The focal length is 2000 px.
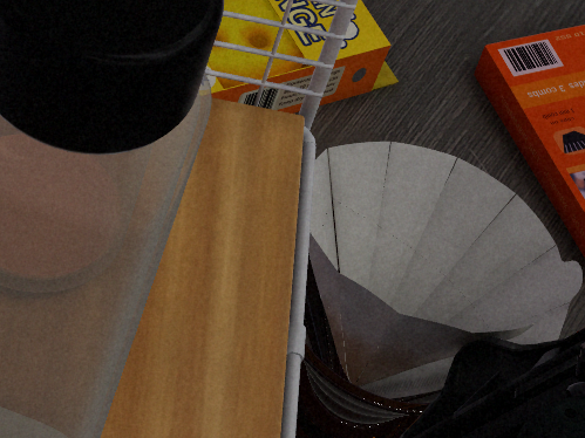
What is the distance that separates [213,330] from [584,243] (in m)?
0.616

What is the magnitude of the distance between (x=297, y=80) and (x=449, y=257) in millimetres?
291

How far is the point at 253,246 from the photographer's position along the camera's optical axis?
54.7 centimetres

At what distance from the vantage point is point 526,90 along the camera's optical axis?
1.150m

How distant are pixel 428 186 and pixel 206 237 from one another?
0.294 m

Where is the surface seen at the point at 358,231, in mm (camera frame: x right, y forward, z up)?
(27, 830, -5)

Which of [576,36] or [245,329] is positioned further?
[576,36]

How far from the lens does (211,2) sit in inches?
13.27

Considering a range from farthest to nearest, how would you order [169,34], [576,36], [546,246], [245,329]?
[576,36], [546,246], [245,329], [169,34]

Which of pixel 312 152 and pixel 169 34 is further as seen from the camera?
pixel 312 152

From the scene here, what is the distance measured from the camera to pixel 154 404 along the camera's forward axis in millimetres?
509

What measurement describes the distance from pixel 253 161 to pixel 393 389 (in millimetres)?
284

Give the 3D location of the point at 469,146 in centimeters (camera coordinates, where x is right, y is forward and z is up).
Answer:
(10.1, 114.7, 4.1)

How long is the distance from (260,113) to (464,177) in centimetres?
26.2

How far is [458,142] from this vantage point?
114.7cm

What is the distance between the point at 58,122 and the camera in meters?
0.336

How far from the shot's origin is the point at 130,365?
0.514 meters

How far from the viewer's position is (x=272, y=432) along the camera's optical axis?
1.683ft

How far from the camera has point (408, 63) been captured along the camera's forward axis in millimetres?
1174

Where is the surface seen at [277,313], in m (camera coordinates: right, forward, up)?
(-0.004, 0.535, -0.025)

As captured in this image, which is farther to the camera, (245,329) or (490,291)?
(490,291)

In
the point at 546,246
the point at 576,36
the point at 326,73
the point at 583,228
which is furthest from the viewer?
the point at 576,36

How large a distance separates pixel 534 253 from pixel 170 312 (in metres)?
0.310
